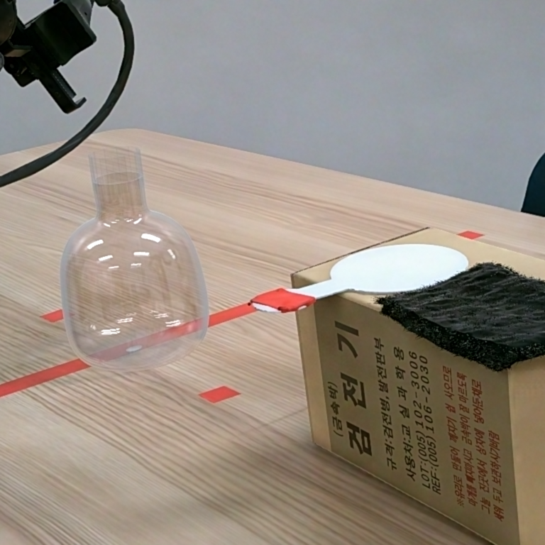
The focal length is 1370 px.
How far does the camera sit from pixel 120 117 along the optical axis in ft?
5.418

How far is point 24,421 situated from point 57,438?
38 millimetres

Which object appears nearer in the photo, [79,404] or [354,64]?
[79,404]

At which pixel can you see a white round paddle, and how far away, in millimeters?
[424,270], 699 millimeters

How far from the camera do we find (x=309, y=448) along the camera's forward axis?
29.67 inches

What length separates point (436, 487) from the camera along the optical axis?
66.2 cm

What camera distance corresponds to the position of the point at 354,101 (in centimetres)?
165.2

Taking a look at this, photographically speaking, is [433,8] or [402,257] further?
[433,8]

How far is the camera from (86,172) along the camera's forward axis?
1447 millimetres

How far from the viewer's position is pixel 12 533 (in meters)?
0.693

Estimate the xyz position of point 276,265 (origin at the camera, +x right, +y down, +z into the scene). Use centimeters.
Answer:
(0.3, -0.5, 107.5)

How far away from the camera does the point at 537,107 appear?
1.660 m

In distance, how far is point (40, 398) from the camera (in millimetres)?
861

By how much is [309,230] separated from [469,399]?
552 millimetres

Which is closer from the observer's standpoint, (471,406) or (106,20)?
(471,406)

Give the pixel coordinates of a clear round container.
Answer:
[117,323]

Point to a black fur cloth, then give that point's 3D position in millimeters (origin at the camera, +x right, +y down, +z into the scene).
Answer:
(470, 319), at (89, 21, 613)

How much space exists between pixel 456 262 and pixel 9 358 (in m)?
0.364

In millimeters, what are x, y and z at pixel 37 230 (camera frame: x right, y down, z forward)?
(-214, -38, 1241)

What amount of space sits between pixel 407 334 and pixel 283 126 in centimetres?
103.6
